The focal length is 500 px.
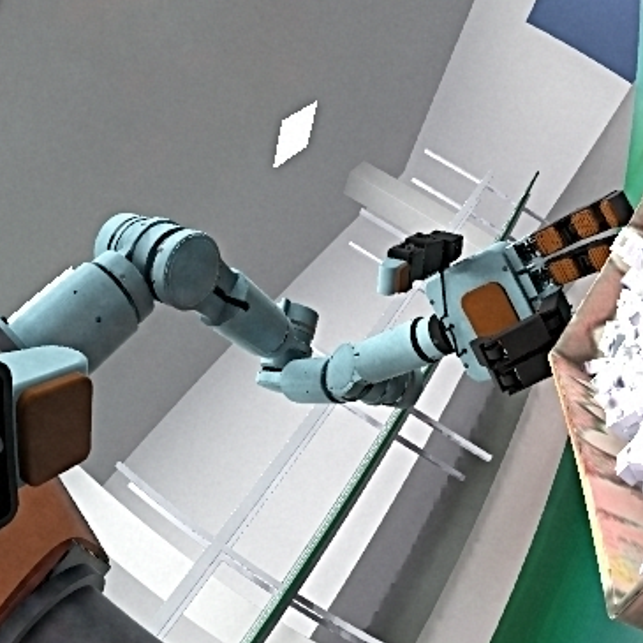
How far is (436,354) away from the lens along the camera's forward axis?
45.9cm

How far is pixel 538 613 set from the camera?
8.96 inches

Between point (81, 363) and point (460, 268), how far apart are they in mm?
361

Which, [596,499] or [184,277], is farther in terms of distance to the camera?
[184,277]

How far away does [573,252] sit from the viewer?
33.4 cm

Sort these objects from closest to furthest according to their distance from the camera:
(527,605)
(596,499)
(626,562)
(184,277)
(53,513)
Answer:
(626,562) → (596,499) → (527,605) → (53,513) → (184,277)

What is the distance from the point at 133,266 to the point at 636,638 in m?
0.54

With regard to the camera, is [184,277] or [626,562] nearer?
[626,562]

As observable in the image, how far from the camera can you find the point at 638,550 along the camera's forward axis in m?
0.11

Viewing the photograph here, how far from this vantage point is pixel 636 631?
145 millimetres

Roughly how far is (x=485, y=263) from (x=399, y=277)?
9.6 centimetres

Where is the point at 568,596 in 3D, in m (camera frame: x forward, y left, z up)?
(0.212, -0.126, -0.147)

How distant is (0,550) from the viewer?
0.29 metres

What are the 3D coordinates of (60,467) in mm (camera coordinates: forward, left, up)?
(83, 50, -27)

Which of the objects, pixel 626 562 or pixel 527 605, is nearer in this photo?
pixel 626 562

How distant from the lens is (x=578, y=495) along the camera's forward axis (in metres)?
0.28

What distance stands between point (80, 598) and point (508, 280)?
0.44m

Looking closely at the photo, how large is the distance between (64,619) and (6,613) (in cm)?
4.8

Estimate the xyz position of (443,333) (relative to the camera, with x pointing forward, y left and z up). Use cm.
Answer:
(44.2, -11.0, -1.1)

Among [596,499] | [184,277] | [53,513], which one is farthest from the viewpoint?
[184,277]

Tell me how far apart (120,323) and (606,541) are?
0.50 metres

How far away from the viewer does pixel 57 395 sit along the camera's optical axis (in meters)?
0.08

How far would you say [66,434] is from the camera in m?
0.08
